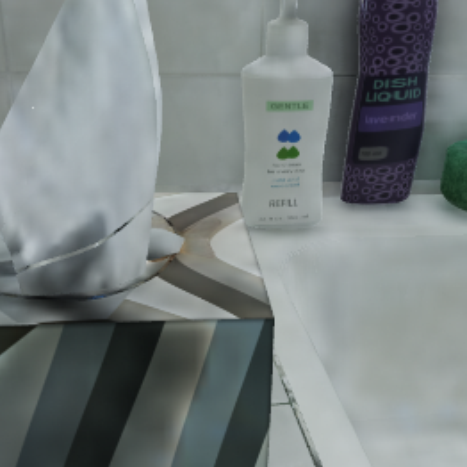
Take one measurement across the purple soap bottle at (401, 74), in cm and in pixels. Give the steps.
Actual size ~ 6.4 cm
Edge pixels: (358, 70), (427, 77)
Apparent size = sqrt((427 - 358)**2 + (77 - 70)**2) = 69 px
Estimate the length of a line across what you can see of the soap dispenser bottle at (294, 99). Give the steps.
Actual size ~ 7.2 cm
Edge pixels: (242, 99), (331, 100)
Apparent size = sqrt((331 - 242)**2 + (100 - 99)**2) = 89 px
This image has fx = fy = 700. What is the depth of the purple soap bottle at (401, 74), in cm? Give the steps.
Distance = focal length * actual size / apparent size = 700 * 6.4 / 69 = 64.9 cm
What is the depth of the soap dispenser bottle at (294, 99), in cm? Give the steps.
Distance = focal length * actual size / apparent size = 700 * 7.2 / 89 = 56.6 cm
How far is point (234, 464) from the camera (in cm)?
18.0
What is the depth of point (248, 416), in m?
0.175
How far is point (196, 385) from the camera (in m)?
0.169
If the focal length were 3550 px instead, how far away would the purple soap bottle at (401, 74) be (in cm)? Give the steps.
Distance = focal length * actual size / apparent size = 3550 * 6.4 / 69 = 329.3 cm
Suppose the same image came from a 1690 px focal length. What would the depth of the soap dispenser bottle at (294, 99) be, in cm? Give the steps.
Distance = focal length * actual size / apparent size = 1690 * 7.2 / 89 = 136.7 cm
